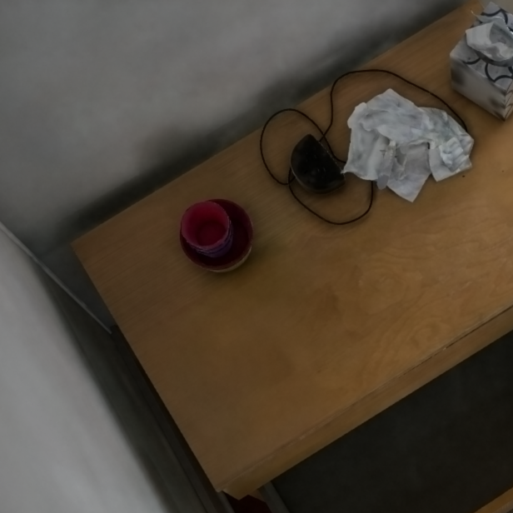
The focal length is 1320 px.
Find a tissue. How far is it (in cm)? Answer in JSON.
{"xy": [499, 51], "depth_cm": 205.6}
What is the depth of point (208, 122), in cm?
219.7
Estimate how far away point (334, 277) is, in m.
2.140
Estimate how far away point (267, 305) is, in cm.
213.3
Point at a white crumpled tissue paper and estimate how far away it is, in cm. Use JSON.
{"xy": [396, 170], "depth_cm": 212.5}
